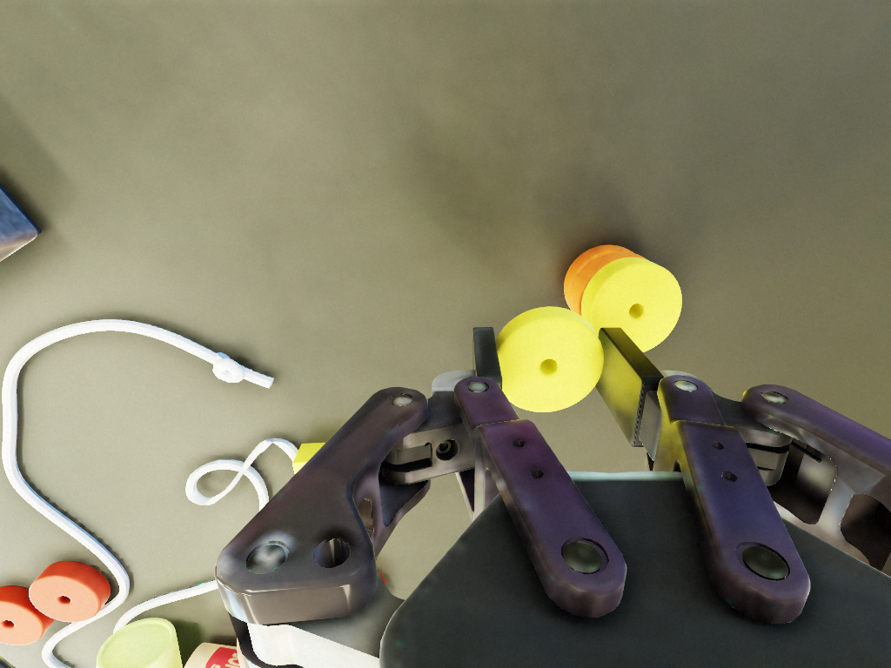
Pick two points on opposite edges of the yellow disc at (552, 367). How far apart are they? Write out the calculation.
True size ≈ 3.5 cm
Edge pixels: (544, 307), (558, 410)
Apparent size = sqrt((558 - 544)^2 + (410 - 307)^2) = 104 px
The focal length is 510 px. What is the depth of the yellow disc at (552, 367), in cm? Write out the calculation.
Distance from the camera = focal length * true size / apparent size = 510 * 3.5 / 104 = 17.2 cm
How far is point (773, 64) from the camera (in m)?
0.181
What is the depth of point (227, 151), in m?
0.191
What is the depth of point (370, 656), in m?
0.072
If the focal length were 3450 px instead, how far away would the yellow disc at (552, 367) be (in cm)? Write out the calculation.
Distance from the camera = focal length * true size / apparent size = 3450 * 3.5 / 104 = 116.1 cm
